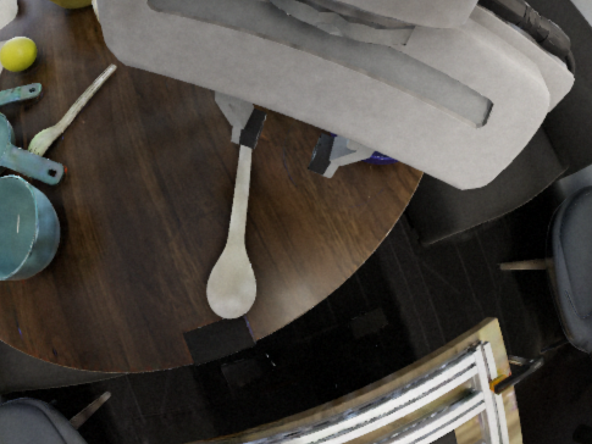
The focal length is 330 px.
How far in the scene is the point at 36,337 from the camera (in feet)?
0.74

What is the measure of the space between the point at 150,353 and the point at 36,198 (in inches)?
6.14

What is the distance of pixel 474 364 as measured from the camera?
1.491 feet

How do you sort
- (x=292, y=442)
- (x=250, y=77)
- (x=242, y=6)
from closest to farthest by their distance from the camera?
(x=242, y=6), (x=250, y=77), (x=292, y=442)

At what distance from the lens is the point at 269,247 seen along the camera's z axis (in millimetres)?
257

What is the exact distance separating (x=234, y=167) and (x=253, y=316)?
12.2 cm

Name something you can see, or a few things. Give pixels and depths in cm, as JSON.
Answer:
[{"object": "large teal measuring cup", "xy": [11, 220], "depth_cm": 23.2}, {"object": "yellow lemon", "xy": [20, 51], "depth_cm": 24.7}, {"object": "wooden spoon", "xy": [234, 293], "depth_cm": 24.6}]

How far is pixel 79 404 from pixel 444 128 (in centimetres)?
168.4

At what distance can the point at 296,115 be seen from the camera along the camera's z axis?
14.1 cm

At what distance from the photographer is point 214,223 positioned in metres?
0.26

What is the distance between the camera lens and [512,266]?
1260 mm

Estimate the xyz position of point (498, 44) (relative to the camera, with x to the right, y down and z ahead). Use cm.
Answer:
(7.4, -5.8, 8.9)

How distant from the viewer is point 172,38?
0.11 meters

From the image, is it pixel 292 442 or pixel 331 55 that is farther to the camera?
pixel 292 442

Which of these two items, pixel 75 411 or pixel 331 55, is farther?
pixel 75 411

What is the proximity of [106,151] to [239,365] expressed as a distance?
1045 mm

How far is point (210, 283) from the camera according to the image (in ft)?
0.79

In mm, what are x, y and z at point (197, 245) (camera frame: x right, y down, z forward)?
(-78, 20, 254)
